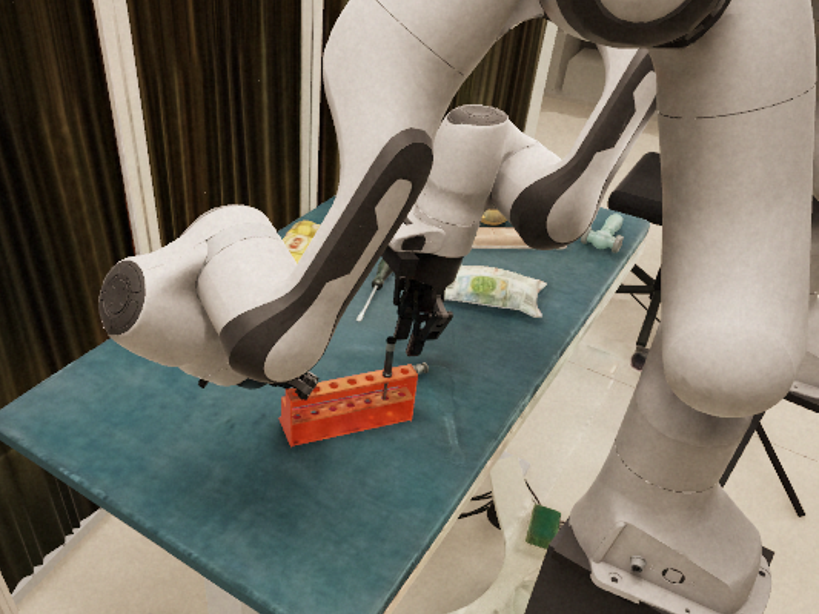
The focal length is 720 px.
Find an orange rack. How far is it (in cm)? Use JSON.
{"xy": [378, 409], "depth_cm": 103.6}
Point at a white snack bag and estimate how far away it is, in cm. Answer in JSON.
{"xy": [520, 289], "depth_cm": 124.0}
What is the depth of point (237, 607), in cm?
114.0
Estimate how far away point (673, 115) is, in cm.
56.6
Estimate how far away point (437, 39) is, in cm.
52.5
